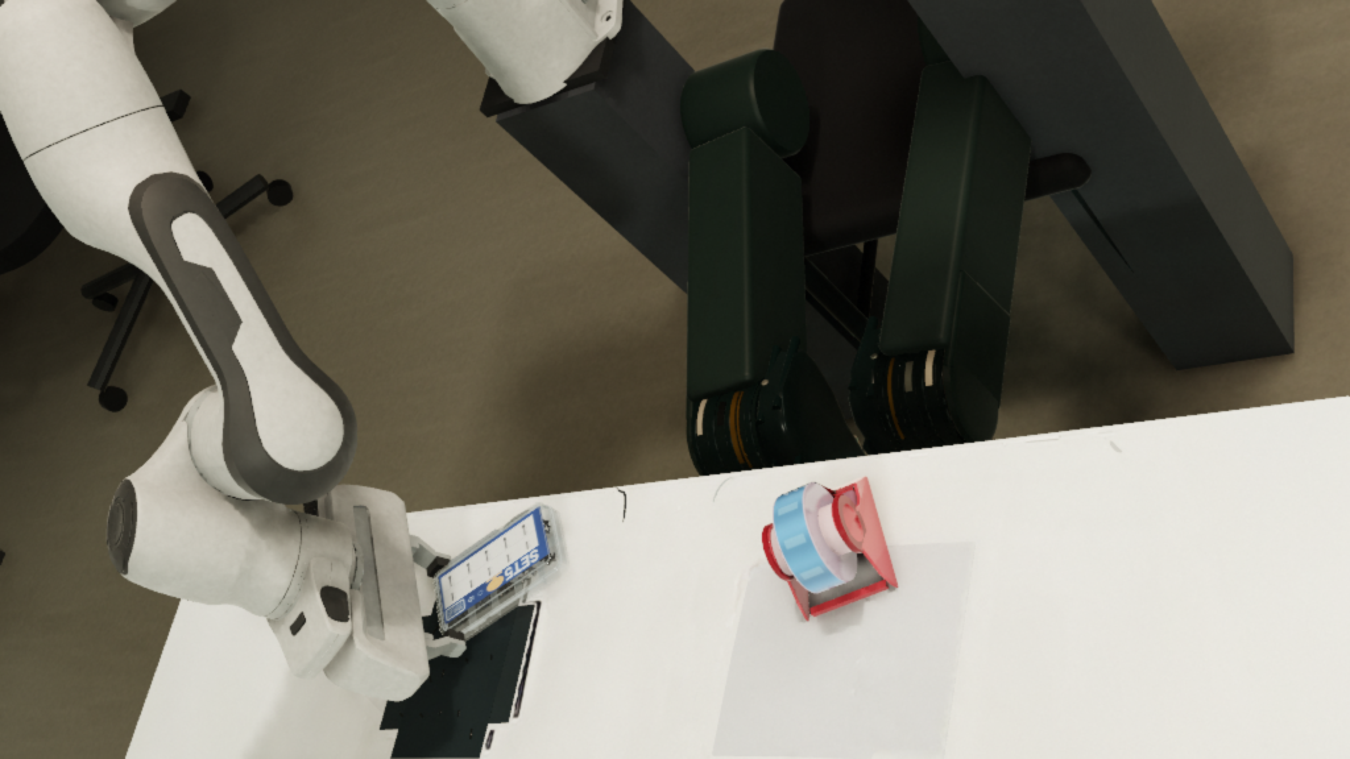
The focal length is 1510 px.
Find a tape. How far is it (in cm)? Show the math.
Position in the image: (802, 548)
Endpoints: (804, 484), (849, 603)
Span in pixels = sqrt((849 - 804)**2 + (603 - 484)**2) = 127 px
True span ~ 9.3 cm
Distance from the camera = focal length * true span / span in pixels = 1510 * 9.3 / 127 = 110.6 cm
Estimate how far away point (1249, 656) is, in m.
0.90
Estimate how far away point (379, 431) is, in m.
2.78
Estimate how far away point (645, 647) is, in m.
1.17
